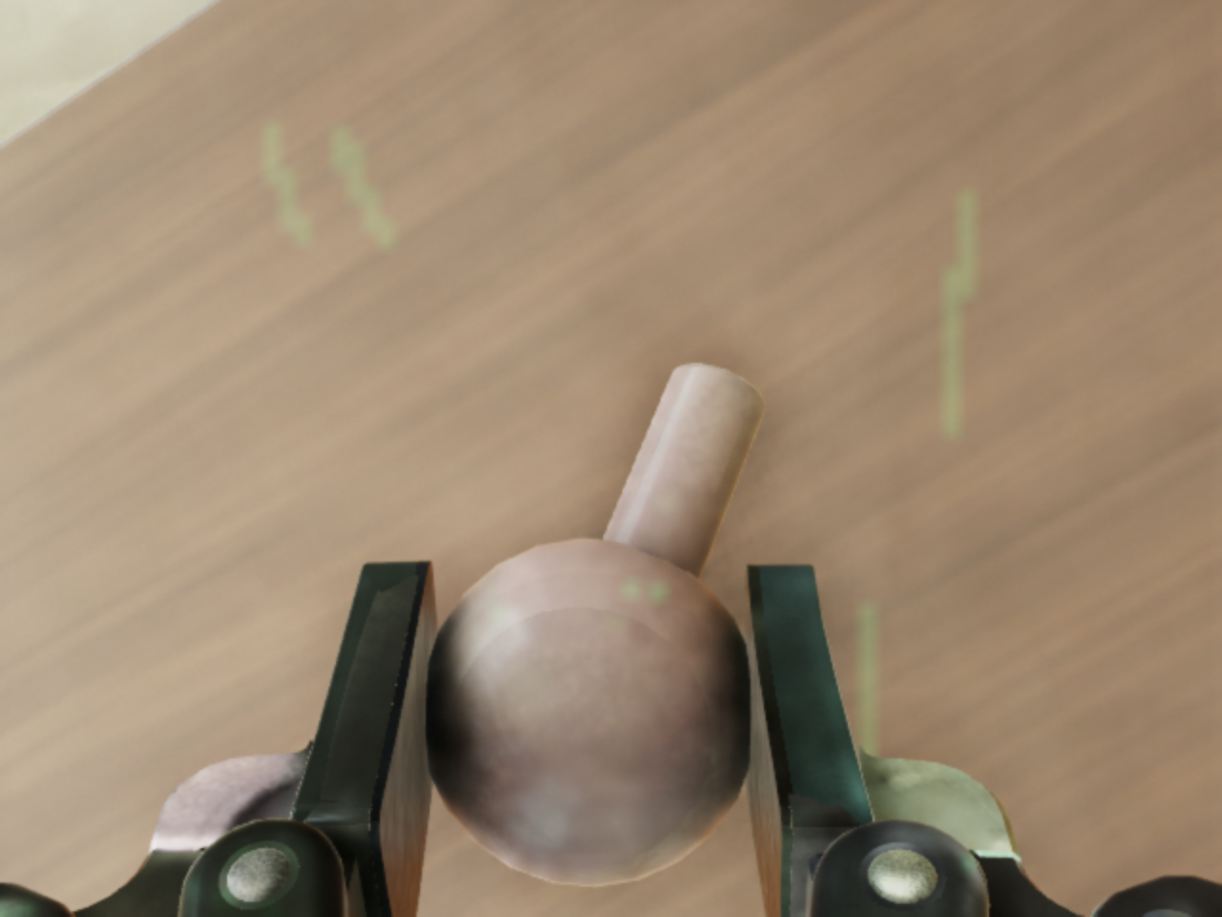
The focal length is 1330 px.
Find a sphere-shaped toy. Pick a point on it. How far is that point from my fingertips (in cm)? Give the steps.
Where the fingertips would meet: at (591, 629), depth ~ 14.3 cm
Sphere-shaped toy: at (598, 788), depth ~ 12.3 cm
Forward = object depth - fingertip depth = 12.3 - 14.3 = -2.0 cm
Right of the fingertips ~ 0.1 cm
Down from the fingertips ~ 1.2 cm
Total distance = sqrt(forward**2 + right**2 + down**2) = sqrt((-2.0)**2 + 0.1**2 + 1.2**2) = 2.3 cm
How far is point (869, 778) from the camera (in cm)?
11.4
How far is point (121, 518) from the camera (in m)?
0.184
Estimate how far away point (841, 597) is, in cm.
17.6
